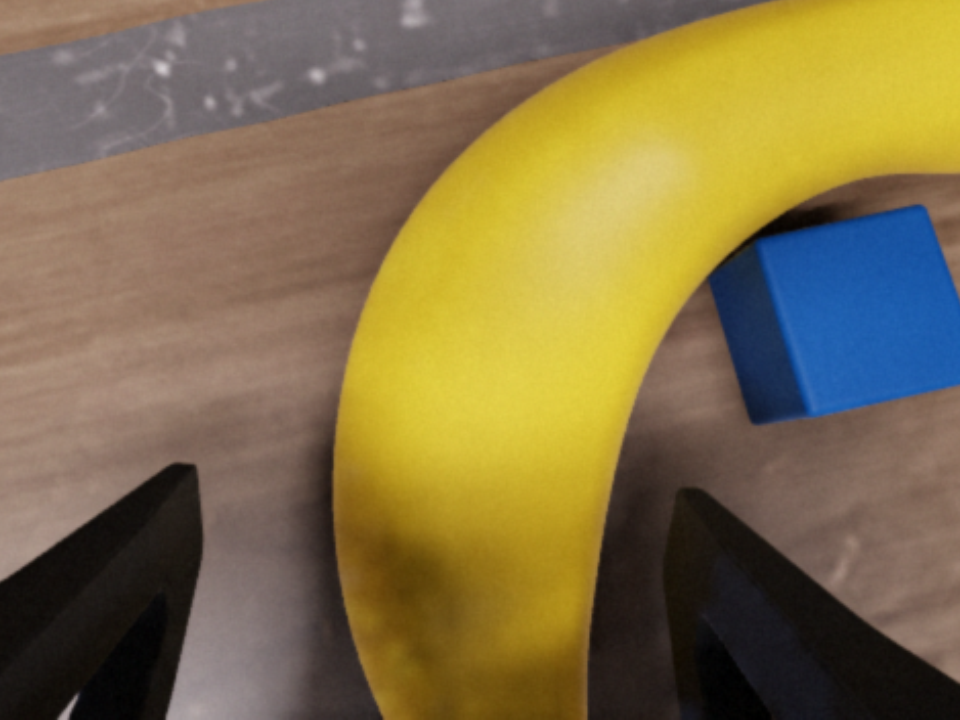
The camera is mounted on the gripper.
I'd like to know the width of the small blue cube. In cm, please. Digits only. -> 3.3
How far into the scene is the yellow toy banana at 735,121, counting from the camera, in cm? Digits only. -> 12.1
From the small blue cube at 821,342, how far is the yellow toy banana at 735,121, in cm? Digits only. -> 3.2
